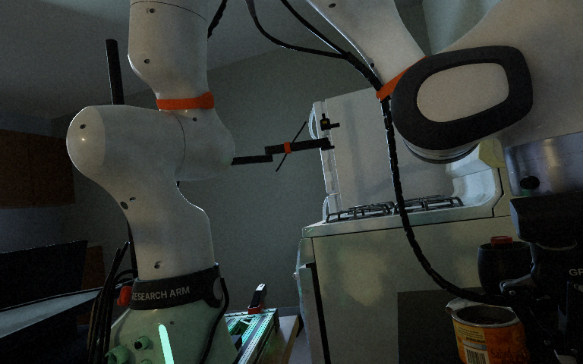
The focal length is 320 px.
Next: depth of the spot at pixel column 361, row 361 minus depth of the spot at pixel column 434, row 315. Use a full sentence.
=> From the viewpoint, the spot at pixel column 361, row 361 is farther than the spot at pixel column 434, row 315 by approximately 31 centimeters.
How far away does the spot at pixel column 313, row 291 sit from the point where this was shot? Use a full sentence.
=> The depth of the spot at pixel column 313, row 291 is 99 centimeters.
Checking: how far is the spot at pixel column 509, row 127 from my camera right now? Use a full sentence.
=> From where the picture was taken, the spot at pixel column 509, row 127 is about 28 centimeters away.
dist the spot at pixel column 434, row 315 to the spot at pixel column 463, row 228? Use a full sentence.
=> distance from the spot at pixel column 434, row 315 to the spot at pixel column 463, row 228 is roughly 33 centimeters
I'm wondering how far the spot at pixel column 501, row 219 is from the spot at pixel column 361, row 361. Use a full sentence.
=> In the real scene, the spot at pixel column 361, row 361 and the spot at pixel column 501, row 219 are separated by 55 centimeters, point to point.
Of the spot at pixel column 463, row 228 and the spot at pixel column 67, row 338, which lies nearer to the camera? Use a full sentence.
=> From the camera's viewpoint, the closer of the spot at pixel column 463, row 228 and the spot at pixel column 67, row 338 is the spot at pixel column 67, row 338.
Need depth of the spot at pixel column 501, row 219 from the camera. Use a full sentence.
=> From the viewpoint of this photo, the spot at pixel column 501, row 219 is 83 centimeters away.
